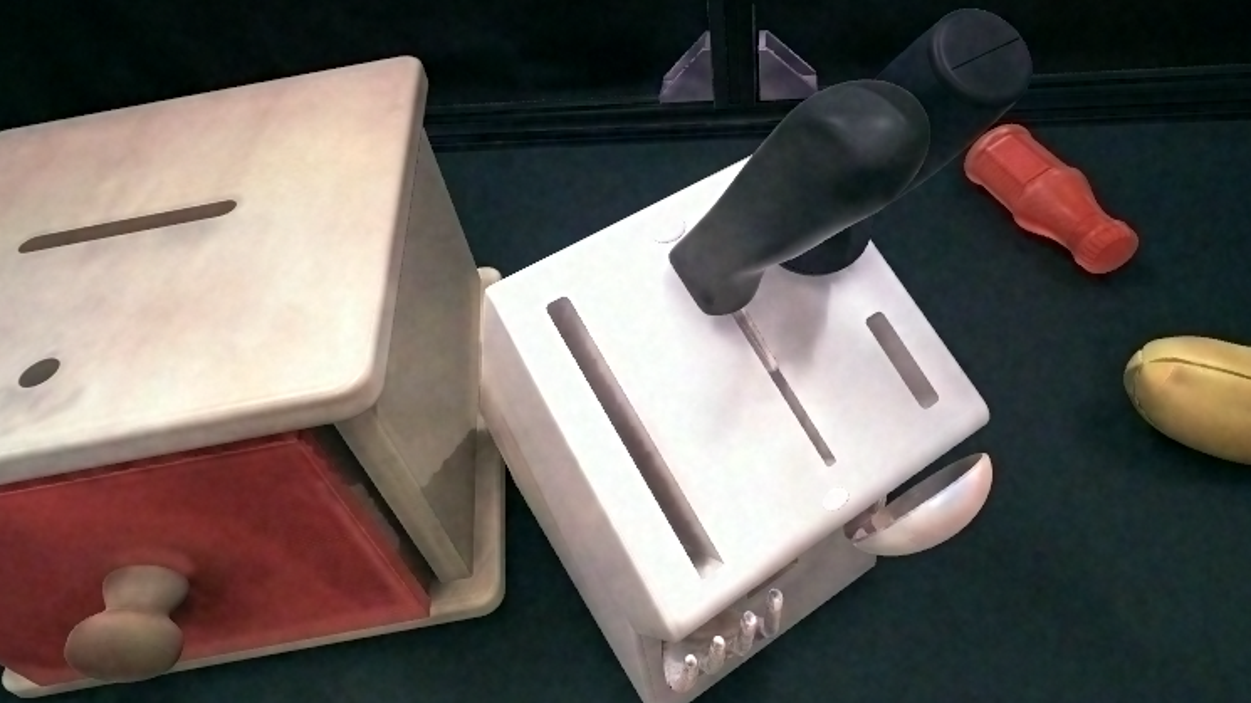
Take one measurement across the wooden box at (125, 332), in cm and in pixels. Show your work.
True span ≈ 17.8 cm
Opposite edges: (85, 115), (188, 669)
Span in pixels = √((188 - 85)² + (669 - 115)²) = 563 px
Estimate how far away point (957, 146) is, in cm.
10.3
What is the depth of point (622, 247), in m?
0.14
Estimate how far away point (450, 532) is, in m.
0.22
